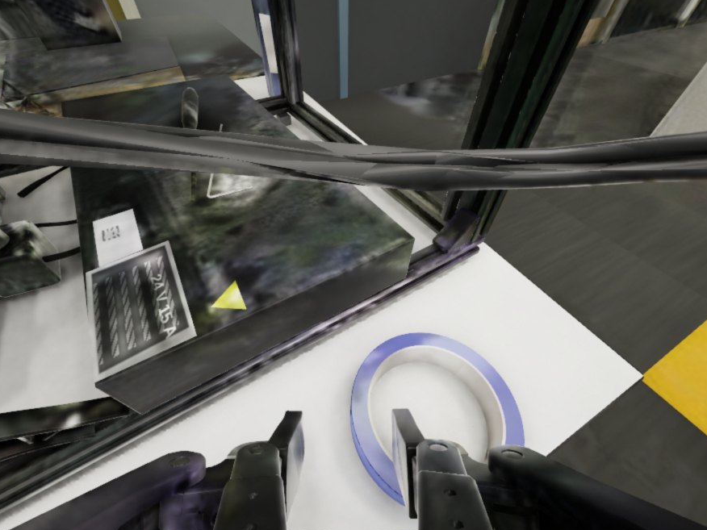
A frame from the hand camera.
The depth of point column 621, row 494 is 6.4 cm.
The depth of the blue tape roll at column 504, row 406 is 18.3 cm.
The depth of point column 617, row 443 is 98.5 cm.
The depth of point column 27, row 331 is 23.3 cm.
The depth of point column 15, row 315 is 24.3 cm.
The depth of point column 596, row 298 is 137.2 cm.
